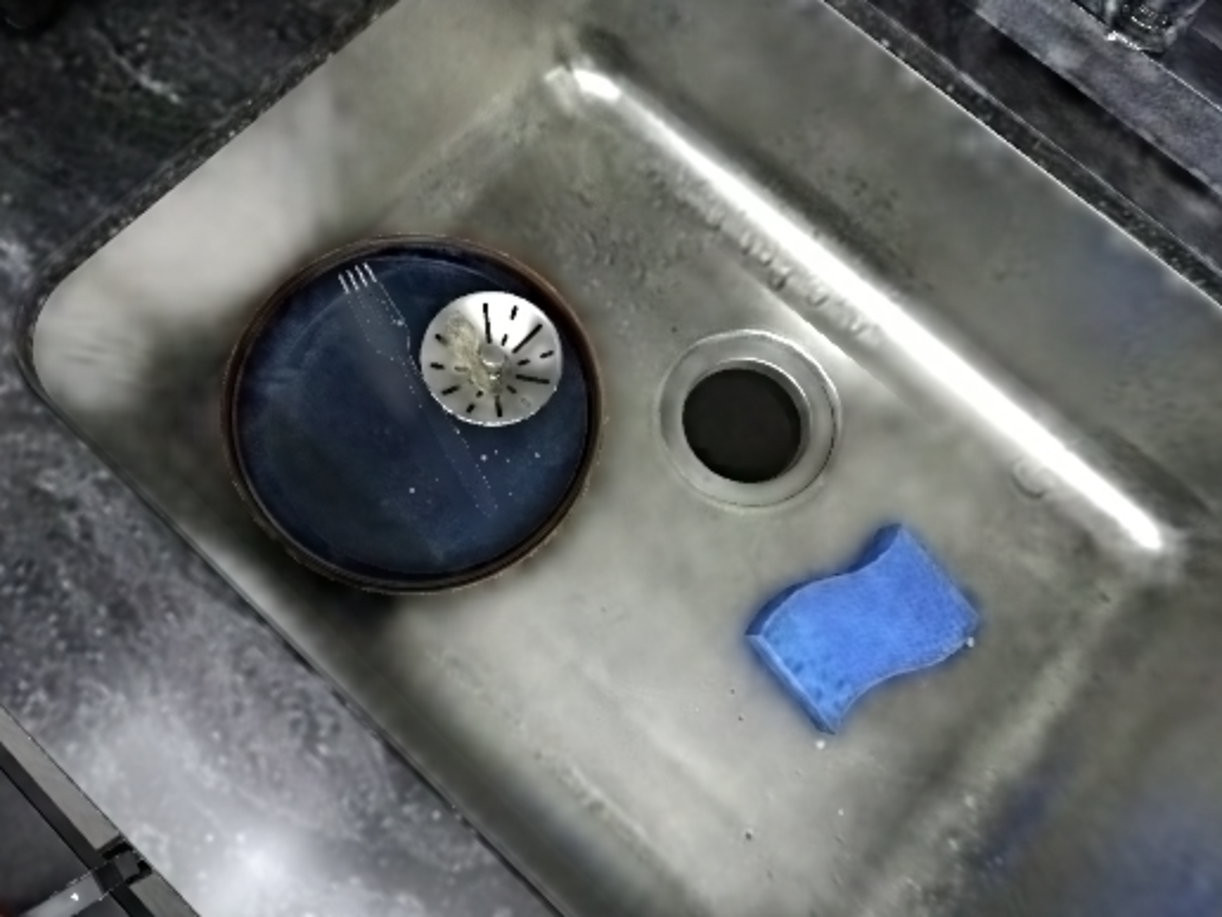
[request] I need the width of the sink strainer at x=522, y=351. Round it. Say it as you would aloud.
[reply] Eight centimetres
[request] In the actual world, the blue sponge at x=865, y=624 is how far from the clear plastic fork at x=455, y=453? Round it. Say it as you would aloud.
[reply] Twenty-six centimetres
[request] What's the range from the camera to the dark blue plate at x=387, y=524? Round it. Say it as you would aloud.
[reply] Thirty-nine centimetres
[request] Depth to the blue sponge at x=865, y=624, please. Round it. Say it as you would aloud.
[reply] Thirty-nine centimetres
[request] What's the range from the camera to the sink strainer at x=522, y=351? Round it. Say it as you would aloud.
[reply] Forty-one centimetres
